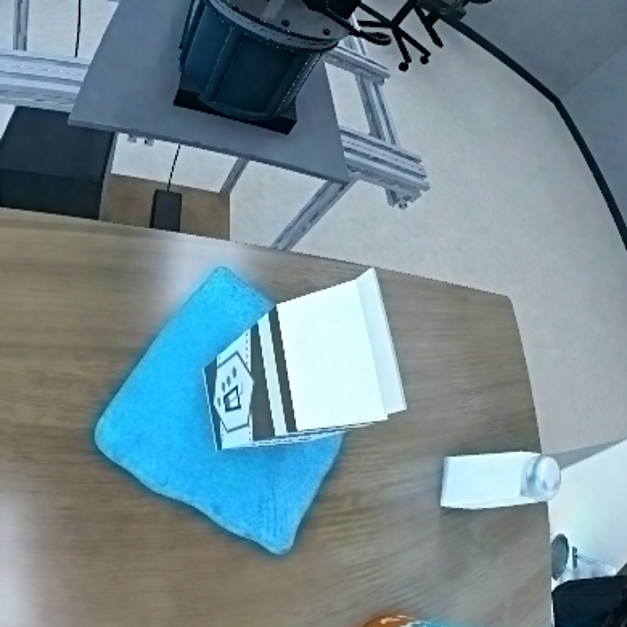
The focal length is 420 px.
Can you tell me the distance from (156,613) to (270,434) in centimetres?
11.0

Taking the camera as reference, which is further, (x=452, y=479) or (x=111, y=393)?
(x=452, y=479)

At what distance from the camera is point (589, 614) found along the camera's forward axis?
0.447 feet

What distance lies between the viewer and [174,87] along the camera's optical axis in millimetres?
249

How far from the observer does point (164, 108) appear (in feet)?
0.782

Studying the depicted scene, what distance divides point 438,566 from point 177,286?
0.230m

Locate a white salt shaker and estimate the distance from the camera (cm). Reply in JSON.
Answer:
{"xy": [462, 473], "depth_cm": 23.7}

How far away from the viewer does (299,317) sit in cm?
12.6

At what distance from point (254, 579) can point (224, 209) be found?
839 mm

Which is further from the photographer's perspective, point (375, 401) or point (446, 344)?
point (446, 344)

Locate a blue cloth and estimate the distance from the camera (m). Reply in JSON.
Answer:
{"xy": [155, 439], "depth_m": 0.168}

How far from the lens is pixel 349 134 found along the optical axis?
335 mm

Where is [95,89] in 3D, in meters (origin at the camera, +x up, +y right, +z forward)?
(0.145, -0.139, 0.217)

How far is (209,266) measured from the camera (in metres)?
0.221

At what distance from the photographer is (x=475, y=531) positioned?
248 millimetres

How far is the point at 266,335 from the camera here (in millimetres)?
136

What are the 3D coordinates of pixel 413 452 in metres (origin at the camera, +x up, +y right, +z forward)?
(-0.086, 0.063, 0.245)

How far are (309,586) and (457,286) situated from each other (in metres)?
0.244

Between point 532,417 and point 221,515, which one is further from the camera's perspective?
point 532,417
